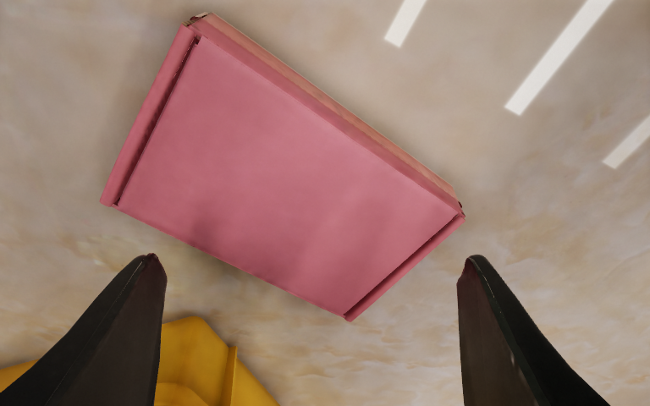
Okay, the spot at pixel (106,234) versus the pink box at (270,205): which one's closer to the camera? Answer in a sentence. In the depth comparison of the spot at pixel (106,234) and the pink box at (270,205), the closer one is the pink box at (270,205).
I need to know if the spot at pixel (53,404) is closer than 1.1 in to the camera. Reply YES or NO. NO.
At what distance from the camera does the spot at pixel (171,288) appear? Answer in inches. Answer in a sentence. Seen from the camera, the spot at pixel (171,288) lies at a depth of 8.0 in.
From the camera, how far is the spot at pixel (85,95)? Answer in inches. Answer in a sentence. The spot at pixel (85,95) is at a depth of 5.6 in.
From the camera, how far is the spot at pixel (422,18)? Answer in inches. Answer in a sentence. The spot at pixel (422,18) has a depth from the camera of 5.1 in.
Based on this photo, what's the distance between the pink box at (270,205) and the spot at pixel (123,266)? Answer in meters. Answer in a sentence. distance from the pink box at (270,205) to the spot at pixel (123,266) is roughly 0.108 m
